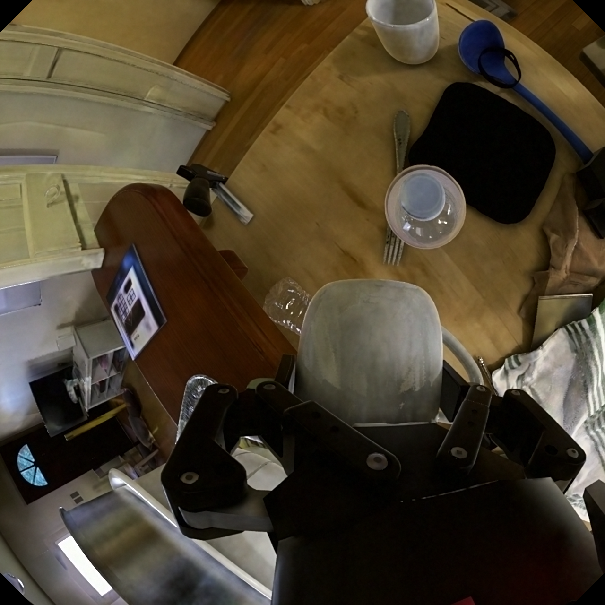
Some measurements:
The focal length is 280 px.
> depth from camera for the spot at pixel (577, 441)
Answer in a sentence.
I'd say 9.4 in.
> Please tell me the depth of the booklet at (135, 325) as seen from the camera. Tell me briefly.
Roughly 15.1 in from the viewpoint.
> depth of the silver fork at (403, 129)
Tell me briefly.
Maybe 11.6 in.
> What's the depth to the black pot holder at (465, 123)? Answer in a sentence.
The camera is 9.9 in from the black pot holder at (465, 123).
> The spot at pixel (490, 467) closer than the spot at pixel (567, 201)?
Yes.
> Which of these is closer to the viewer: the spot at pixel (279, 105) or the spot at pixel (187, 428)? Answer in a sentence.
The spot at pixel (187, 428) is closer to the camera.
> what's the real distance the black pot holder at (465, 123) to the booklet at (135, 325)
Tell me briefly.
21.4 in
> Depth to the spot at pixel (234, 490), please. Tell me briefly.
Roughly 2.3 in from the viewpoint.
